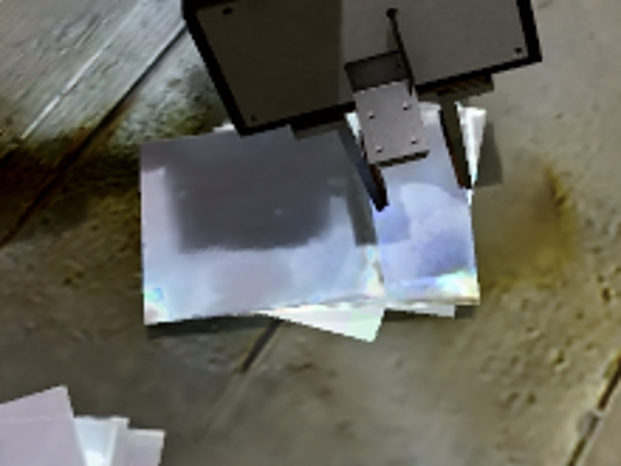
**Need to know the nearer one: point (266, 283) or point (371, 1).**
point (371, 1)

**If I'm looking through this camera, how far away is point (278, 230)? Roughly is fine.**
74 centimeters

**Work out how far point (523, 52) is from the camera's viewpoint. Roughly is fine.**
64 centimeters

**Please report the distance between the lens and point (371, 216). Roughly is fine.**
74 centimeters

